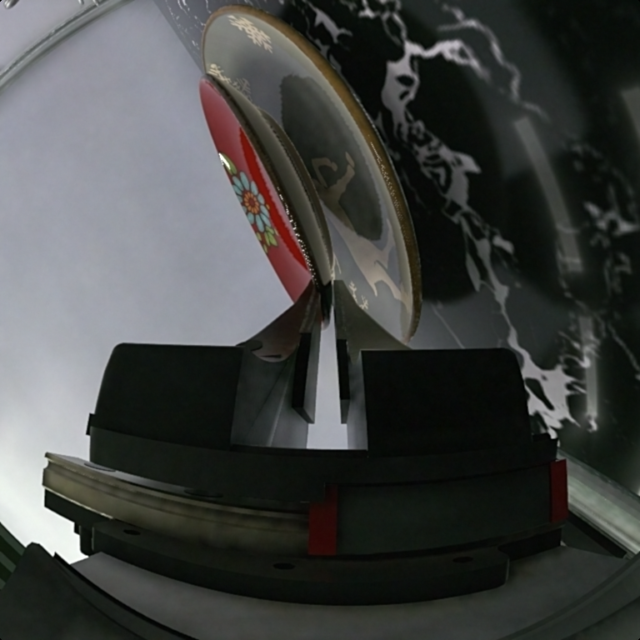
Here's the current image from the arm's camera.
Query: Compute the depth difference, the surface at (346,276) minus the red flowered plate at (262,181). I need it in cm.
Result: around 4.0 centimetres
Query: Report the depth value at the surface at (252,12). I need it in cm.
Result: around 6.4 centimetres
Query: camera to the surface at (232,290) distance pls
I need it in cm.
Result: around 39.8 centimetres
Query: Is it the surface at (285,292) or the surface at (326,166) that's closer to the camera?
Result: the surface at (326,166)
